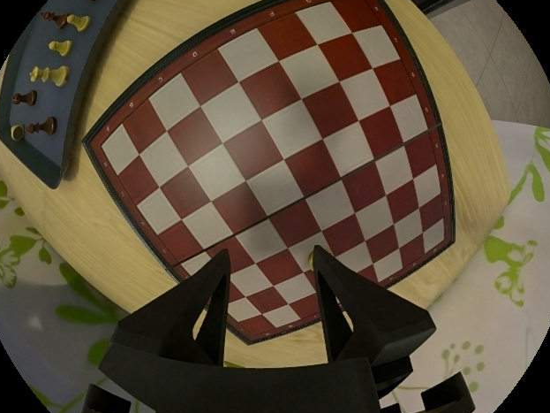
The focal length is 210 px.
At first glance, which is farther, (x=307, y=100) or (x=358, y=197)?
(x=358, y=197)

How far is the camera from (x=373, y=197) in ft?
0.574

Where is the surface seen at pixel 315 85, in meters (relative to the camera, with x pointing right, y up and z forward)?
(0.031, 0.092, 0.139)

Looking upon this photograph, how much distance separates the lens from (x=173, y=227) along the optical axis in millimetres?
177

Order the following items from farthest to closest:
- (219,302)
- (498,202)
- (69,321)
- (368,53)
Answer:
(498,202) > (69,321) > (368,53) > (219,302)

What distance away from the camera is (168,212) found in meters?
0.172

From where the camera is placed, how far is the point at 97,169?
152 millimetres

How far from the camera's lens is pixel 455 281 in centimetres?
26.7

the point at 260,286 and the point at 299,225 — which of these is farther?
the point at 260,286

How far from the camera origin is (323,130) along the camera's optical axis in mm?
152

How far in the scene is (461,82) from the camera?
0.502 ft

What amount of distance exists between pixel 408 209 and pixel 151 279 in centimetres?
32.1

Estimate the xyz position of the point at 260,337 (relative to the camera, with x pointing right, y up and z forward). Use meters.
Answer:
(-0.018, -0.176, 0.244)

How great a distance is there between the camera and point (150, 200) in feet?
0.547

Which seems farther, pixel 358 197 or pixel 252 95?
pixel 358 197

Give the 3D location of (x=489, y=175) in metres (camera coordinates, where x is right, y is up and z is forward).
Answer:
(0.333, 0.047, 0.199)

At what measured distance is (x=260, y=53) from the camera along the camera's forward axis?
0.129m

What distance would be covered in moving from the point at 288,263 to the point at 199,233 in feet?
0.292

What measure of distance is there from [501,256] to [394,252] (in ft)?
0.857

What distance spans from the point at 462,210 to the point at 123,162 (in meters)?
0.417

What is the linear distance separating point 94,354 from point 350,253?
36.3 cm

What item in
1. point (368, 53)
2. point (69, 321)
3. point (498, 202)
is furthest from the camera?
point (498, 202)

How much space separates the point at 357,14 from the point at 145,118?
20.2cm
